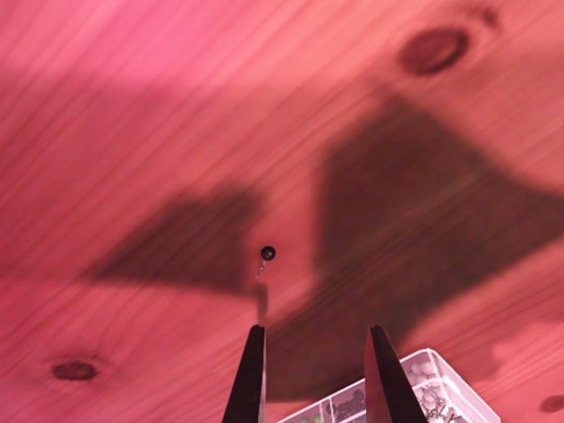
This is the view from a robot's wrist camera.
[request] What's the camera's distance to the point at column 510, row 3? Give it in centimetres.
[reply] 10.3 cm
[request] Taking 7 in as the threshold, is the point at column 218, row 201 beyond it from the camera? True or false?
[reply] false
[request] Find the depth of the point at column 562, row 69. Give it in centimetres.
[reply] 11.2 cm
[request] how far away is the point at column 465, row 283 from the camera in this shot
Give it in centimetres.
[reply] 15.0 cm
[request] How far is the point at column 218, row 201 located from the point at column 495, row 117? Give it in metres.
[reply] 0.076 m
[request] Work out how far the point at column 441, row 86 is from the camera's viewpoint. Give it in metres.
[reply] 0.113 m
